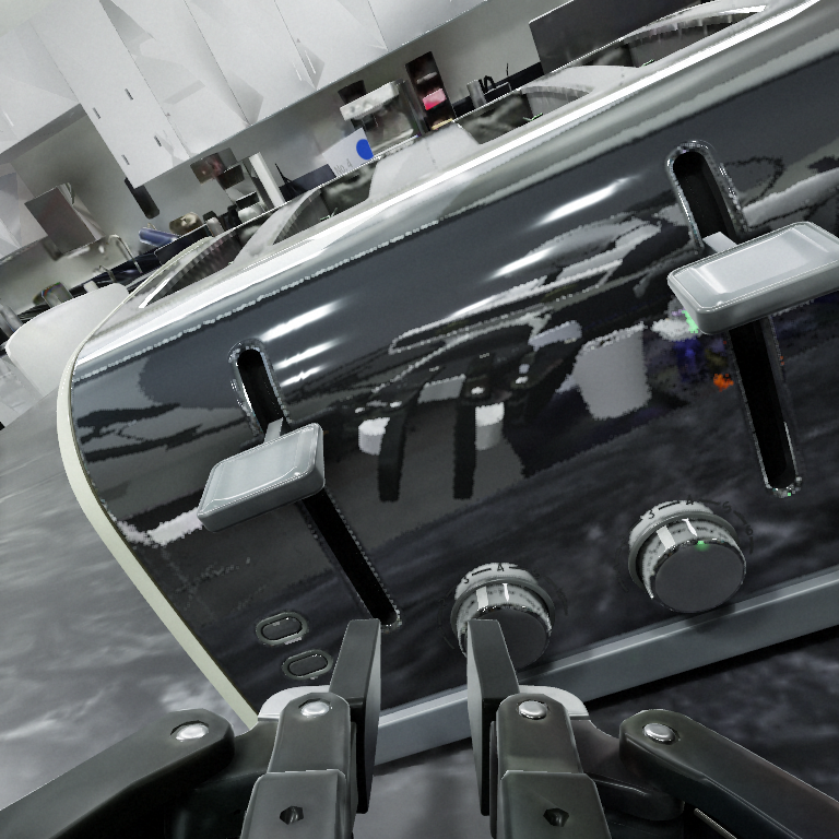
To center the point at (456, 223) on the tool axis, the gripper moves 0.9 centimetres to the right and 10.4 centimetres up.
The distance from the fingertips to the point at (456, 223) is 10.8 centimetres.
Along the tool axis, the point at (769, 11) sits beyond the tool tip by 3.7 centimetres.
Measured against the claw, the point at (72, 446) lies left.
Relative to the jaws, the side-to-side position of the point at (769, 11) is 9.2 centimetres to the right.
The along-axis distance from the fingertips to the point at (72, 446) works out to 4.0 centimetres.
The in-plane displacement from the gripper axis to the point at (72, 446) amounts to 10.1 centimetres to the left and 4.4 centimetres up.
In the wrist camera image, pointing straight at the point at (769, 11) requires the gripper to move up.
